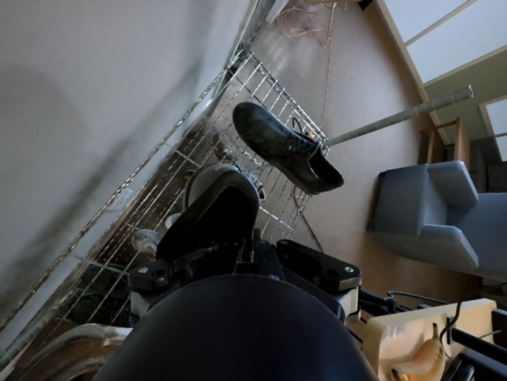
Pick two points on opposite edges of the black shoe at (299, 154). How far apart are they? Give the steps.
Real size ≈ 30.9 cm
Endpoints: (237, 104), (339, 187)
Size in the image = sqrt((339 - 237)^2 + (187 - 104)^2) = 132 px
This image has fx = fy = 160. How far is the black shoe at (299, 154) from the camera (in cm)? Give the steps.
Distance = focal length * real size / size in the image = 160 * 30.9 / 132 = 37.5 cm
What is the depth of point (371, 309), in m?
0.909
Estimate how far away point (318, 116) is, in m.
1.444
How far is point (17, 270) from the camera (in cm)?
25.3
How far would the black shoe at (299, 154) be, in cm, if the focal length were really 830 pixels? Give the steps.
Distance = focal length * real size / size in the image = 830 * 30.9 / 132 = 194.3 cm
